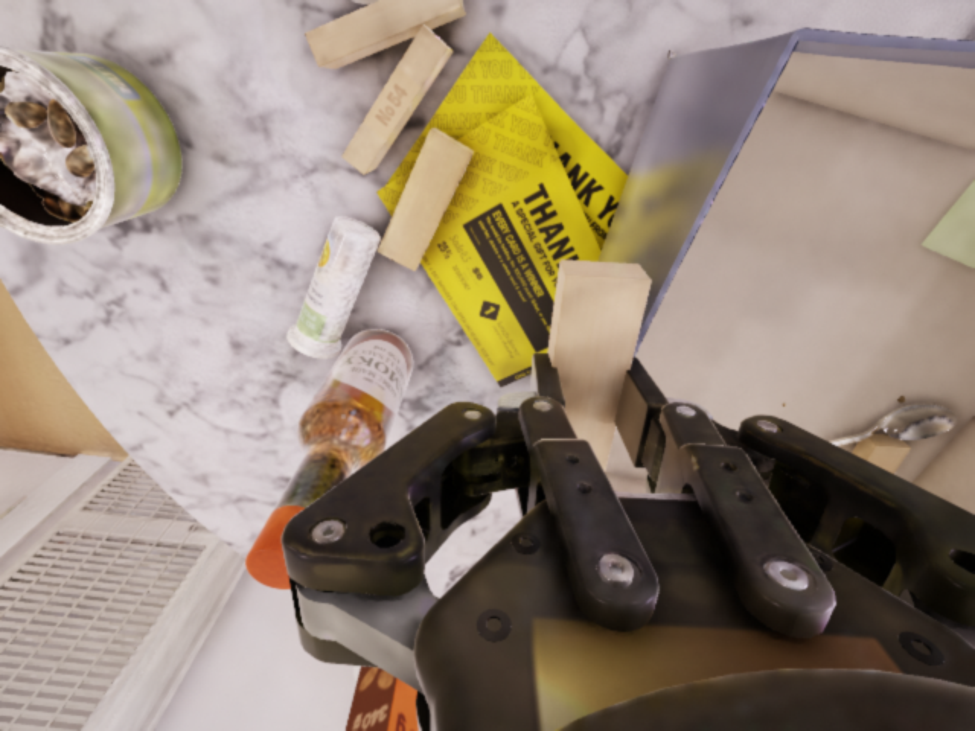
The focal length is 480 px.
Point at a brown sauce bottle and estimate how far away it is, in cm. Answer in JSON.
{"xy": [384, 370], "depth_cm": 29.2}
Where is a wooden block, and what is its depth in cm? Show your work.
Pixel: (370, 136)
Edges: (356, 168), (438, 36)
Span in the image = sqrt((438 - 356)^2 + (168 - 36)^2) = 155 px
Physical span: about 7.6 cm
Distance from the camera = focal length * physical span / span in the image = 480 * 7.6 / 155 = 23.5 cm
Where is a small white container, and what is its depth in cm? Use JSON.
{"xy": [343, 239], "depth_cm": 27.4}
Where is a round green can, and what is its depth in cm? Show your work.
Pixel: (111, 124)
Edges: (90, 54), (90, 236)
Span in the image = 236 - 54 = 182 px
Physical span: about 9.5 cm
Distance from the camera = focal length * physical span / span in the image = 480 * 9.5 / 182 = 25.1 cm
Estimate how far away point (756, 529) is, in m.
0.079
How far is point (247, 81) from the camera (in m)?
0.262
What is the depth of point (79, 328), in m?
0.345
